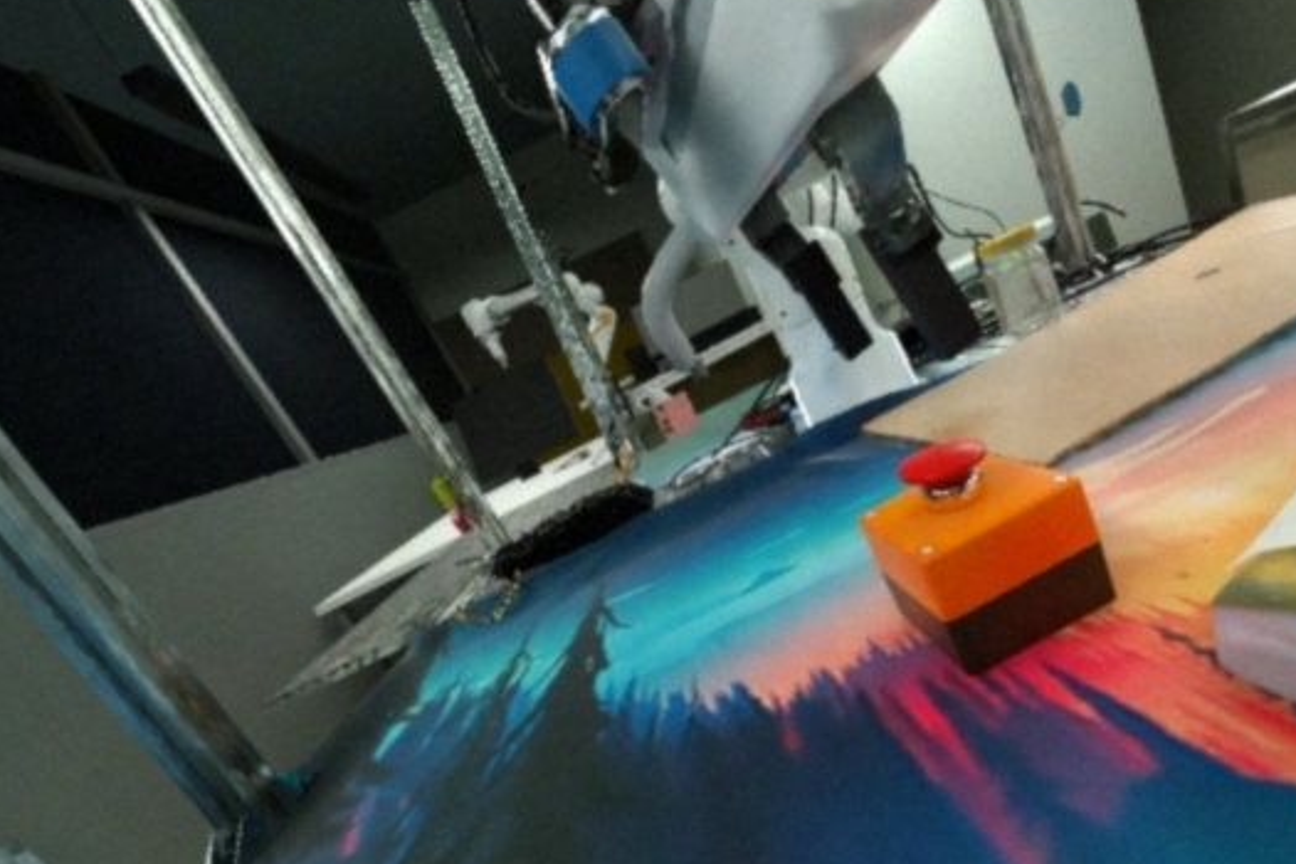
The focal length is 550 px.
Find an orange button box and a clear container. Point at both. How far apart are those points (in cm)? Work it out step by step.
Orange button box: at (993, 583), depth ≈ 22.9 cm
Clear container: at (1030, 277), depth ≈ 68.1 cm
Gap in the image plane ≈ 39.1 cm
Depth gap = 68.1 − 22.9 = 45.2 cm
Distance = √(gap in the image plane² + depth gap²) = √(39.1² + 45.2²) = 59.8 cm
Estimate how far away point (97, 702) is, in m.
1.255
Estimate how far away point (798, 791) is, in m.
0.228
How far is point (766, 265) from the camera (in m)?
0.654
